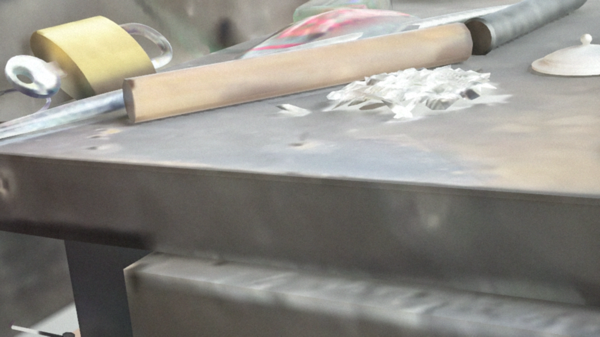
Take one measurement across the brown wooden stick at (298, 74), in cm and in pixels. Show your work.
Physical size ≈ 1.1 cm
Edge pixels: (294, 49), (301, 91)
Apparent size = √((301 − 294)² + (91 − 49)²) = 43 px
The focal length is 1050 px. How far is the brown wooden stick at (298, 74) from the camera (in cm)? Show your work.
Distance = focal length × physical size ÷ apparent size = 1050 × 1.1 ÷ 43 = 26.9 cm
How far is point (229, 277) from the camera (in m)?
0.209
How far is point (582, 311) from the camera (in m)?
0.179
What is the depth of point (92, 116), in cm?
26.6
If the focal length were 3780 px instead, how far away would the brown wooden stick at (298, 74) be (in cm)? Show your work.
Distance = focal length × physical size ÷ apparent size = 3780 × 1.1 ÷ 43 = 96.7 cm
